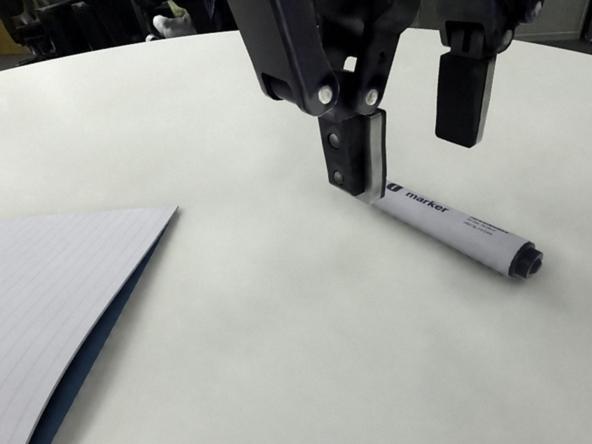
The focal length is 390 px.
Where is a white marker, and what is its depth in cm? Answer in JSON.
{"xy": [469, 234], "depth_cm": 17.6}
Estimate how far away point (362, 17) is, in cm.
11.2
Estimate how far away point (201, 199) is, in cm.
26.0
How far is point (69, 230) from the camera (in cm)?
24.4
